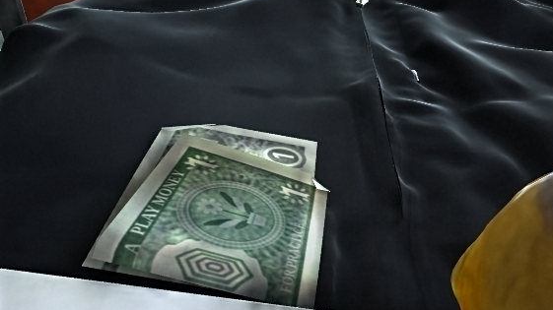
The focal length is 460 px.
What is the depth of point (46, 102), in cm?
18.1
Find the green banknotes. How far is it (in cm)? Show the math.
Pixel: (261, 236)
Endpoints: (125, 189), (323, 228)
Size in pixels = √((323 - 125)² + (228 - 189)²) = 202 px
Physical size ≈ 6.7 cm
Depth = focal length × physical size / size in pixels = 460 × 6.7 / 202 = 15.3 cm
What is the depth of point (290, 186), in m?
0.17
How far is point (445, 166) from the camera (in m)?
0.21
